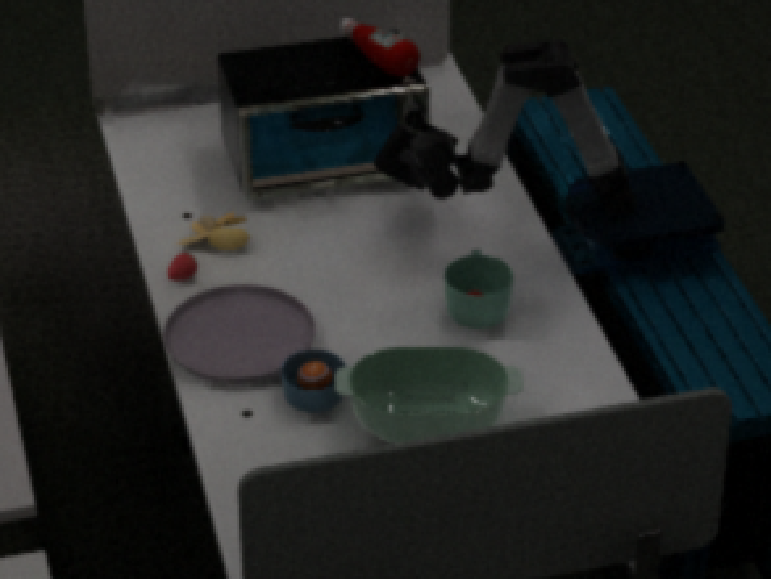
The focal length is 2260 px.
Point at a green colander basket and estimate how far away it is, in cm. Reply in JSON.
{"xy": [411, 388], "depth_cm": 387.7}
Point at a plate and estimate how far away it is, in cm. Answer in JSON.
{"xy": [251, 322], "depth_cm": 406.9}
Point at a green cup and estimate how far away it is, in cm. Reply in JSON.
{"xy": [485, 280], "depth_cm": 410.8}
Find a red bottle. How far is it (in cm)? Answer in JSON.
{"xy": [380, 53], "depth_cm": 432.0}
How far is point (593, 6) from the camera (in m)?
6.108
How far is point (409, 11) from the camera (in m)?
4.676
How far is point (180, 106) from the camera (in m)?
4.661
